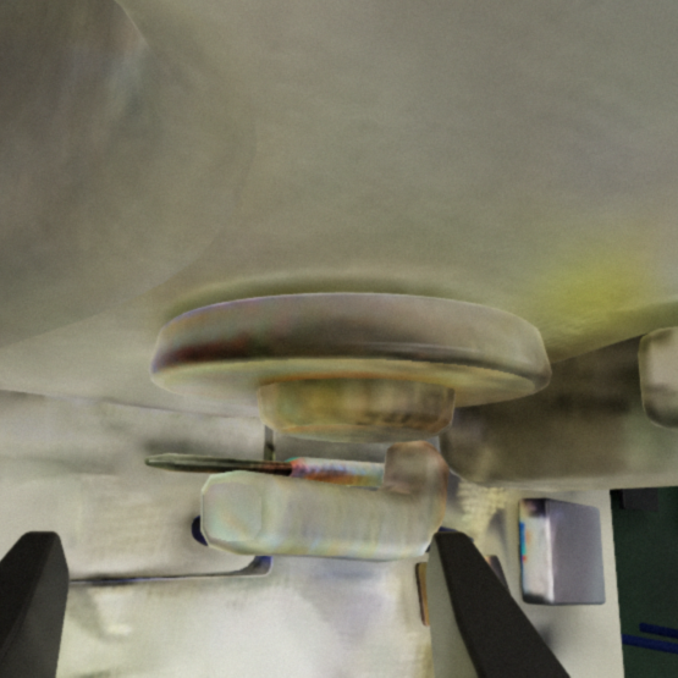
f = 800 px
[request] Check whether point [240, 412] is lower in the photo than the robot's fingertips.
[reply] no
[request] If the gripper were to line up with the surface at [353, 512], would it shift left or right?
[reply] right
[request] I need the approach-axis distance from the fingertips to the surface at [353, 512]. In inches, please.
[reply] approximately 1.9 inches
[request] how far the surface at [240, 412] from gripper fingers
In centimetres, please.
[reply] approximately 14.1 centimetres
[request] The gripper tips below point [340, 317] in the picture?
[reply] yes
